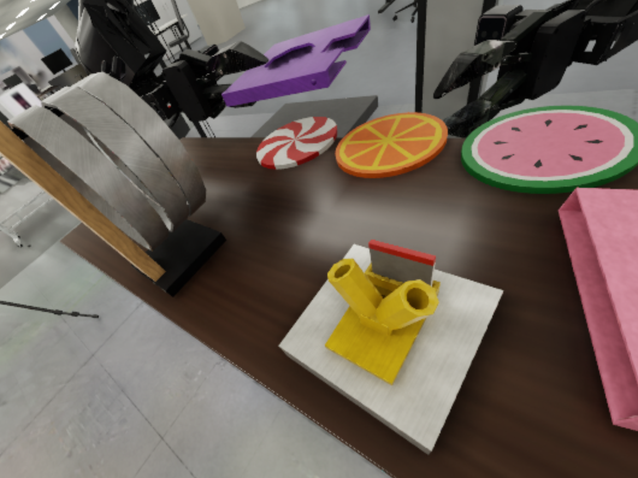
1. camera to the wooden stand at (x=166, y=257) distance pls
1) 0.31 m 2) 0.06 m 3) 0.18 m 4) 0.10 m
1
2. Kindly provide the distance between the wooden stand at (x=166, y=257) and the plinth at (x=460, y=318).
1) 1.19 m 2) 0.31 m 3) 0.61 m
2
3. I need the actual distance from the orange candy at (x=356, y=152) to the watermelon disc at (x=559, y=155), not the on-screen one.
1) 0.13 m 2) 0.19 m 3) 0.28 m
2
4. Which is at a greater distance from the camera, the plinth at (x=460, y=318) or the orange candy at (x=356, y=152)?
1) the plinth 2) the orange candy
2
5. Camera distance of the watermelon disc at (x=559, y=155)?
1) 0.53 m 2) 0.29 m
2
